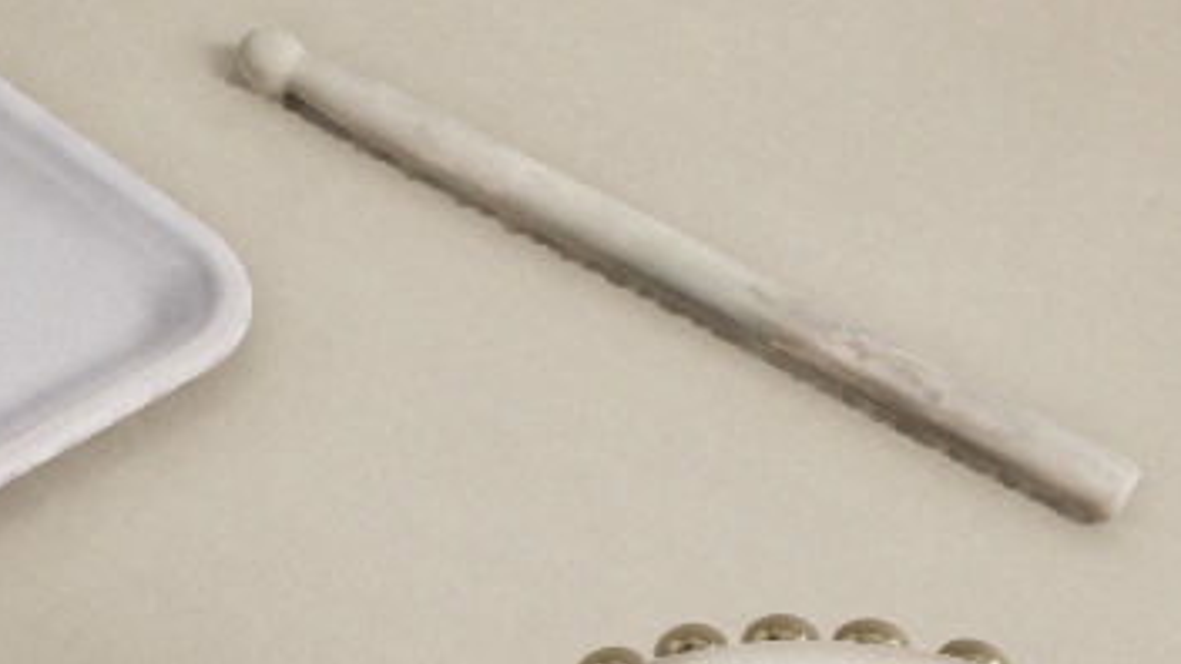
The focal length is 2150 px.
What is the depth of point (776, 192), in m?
0.529
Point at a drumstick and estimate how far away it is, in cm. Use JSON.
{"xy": [900, 390], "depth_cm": 46.0}
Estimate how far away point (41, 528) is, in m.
0.397
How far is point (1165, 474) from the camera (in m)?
0.471
